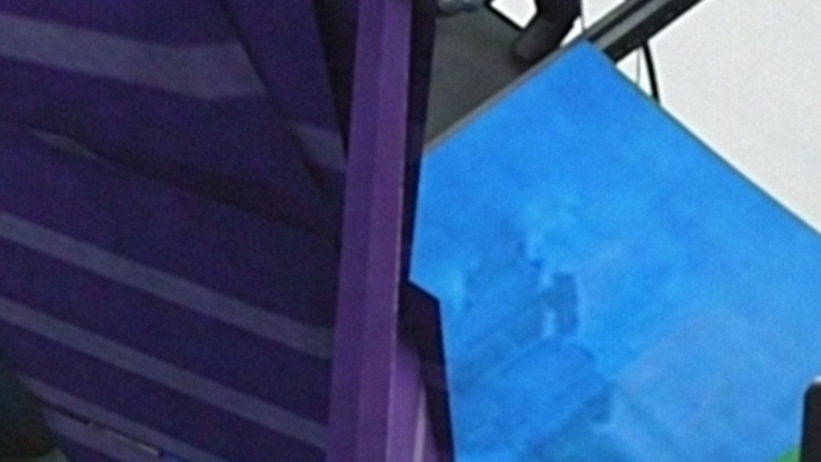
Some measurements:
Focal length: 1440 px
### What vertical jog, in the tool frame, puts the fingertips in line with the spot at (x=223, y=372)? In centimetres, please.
Move the gripper 3.0 centimeters down.

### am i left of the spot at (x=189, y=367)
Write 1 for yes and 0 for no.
0

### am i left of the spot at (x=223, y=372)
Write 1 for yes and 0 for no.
0

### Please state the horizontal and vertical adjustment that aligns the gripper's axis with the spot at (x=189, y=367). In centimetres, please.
It's 3.2 centimeters left and 3.1 centimeters down.

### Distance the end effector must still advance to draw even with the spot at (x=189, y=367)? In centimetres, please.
That'd be 9.6 centimeters.

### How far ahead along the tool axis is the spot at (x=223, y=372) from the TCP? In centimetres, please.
About 9.2 centimeters, forward only.

